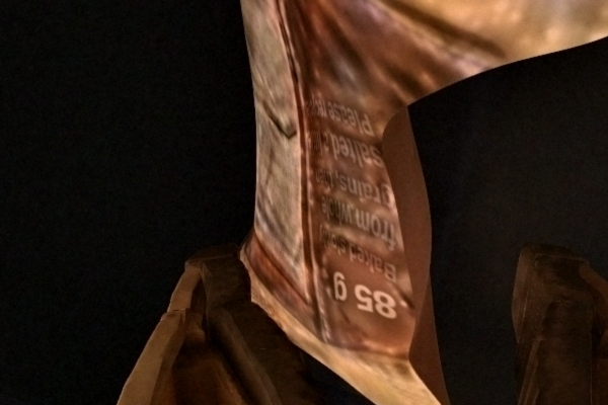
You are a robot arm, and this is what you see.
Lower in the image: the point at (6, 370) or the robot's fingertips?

In the image, the point at (6, 370) appears lower than the robot's fingertips.

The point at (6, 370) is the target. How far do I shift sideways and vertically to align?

258 mm left and 190 mm down, roughly.

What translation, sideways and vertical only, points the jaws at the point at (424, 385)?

You'd go 25 mm right and 74 mm down.

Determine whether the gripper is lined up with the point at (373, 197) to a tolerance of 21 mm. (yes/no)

yes

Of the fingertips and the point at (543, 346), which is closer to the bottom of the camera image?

The point at (543, 346) is closer to the bottom edge than the fingertips.

